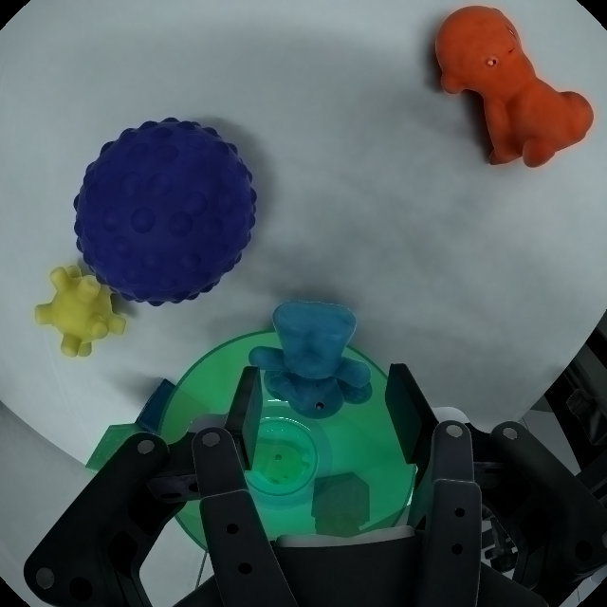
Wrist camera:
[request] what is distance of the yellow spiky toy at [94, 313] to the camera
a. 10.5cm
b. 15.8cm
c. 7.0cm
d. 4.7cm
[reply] b
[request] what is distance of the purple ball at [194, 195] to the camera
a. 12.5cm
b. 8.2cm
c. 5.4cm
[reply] b
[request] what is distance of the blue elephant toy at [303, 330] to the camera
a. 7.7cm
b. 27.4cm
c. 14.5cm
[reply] c
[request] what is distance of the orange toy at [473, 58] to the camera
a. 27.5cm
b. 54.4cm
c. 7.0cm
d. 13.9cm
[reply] c
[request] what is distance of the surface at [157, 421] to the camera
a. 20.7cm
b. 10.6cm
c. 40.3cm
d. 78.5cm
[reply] a
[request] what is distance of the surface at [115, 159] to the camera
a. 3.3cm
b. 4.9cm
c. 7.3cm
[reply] c
